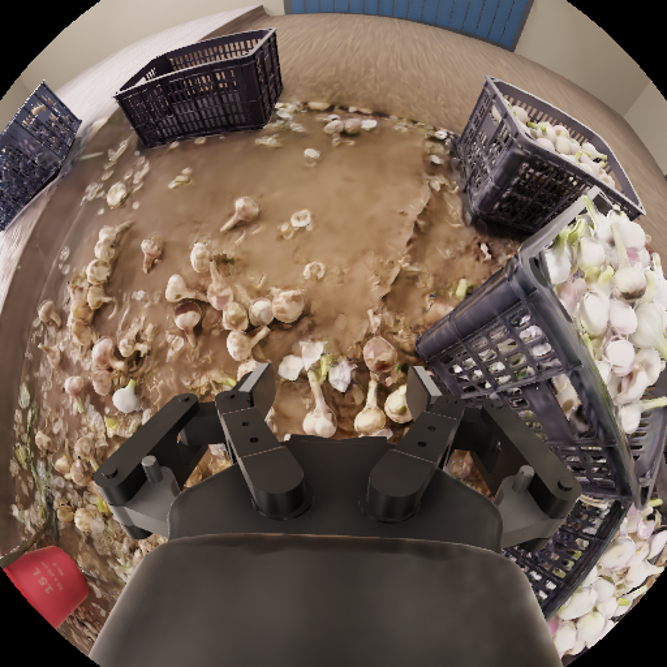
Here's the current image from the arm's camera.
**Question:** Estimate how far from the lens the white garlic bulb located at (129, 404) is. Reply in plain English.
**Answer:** From the viewpoint of this photo, the white garlic bulb located at (129, 404) is 387 millimeters away.

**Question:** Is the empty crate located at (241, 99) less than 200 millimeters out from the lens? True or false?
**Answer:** false

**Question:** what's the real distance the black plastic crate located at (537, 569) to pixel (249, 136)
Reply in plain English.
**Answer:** A straight line from the black plastic crate located at (537, 569) to pixel (249, 136) would be 1071 millimeters long.

